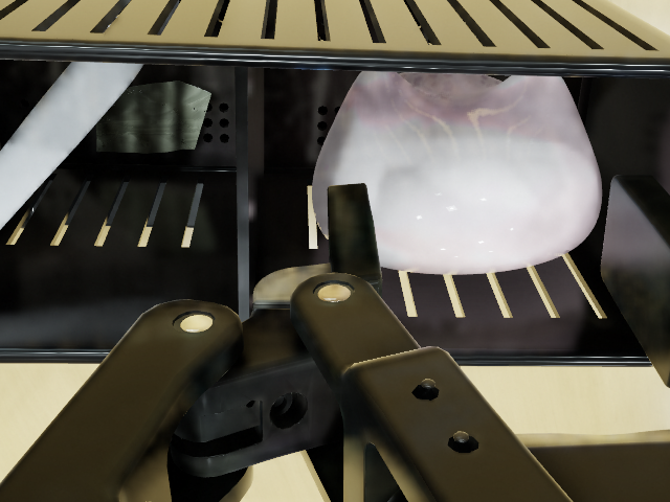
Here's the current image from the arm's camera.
### Estimate how far from the lens the white fork seen at 66,114 is. Give it in millimeters. Number only.
208

### Which one is more in the foreground, point 59,270 or point 152,29?
point 152,29

### how far away is point 359,385 from the camera in this shot
Give it in millimeters. Number only.
100

### Are the camera and point 183,224 separated by more than 400 millimetres? (Y/N)
N

### Range to point 417,118? Give it in millimeters. Number only.
198

### how far away is point 37,180 from the camera in this shot
Give it in millimeters. Number only.
200

### Roughly how far is point 37,180 from the white fork seen at 66,114 in the actual scene? Give it in millimeters. Number only.
18

### Range to point 594,241? Give it in millimeters. Number only.
224

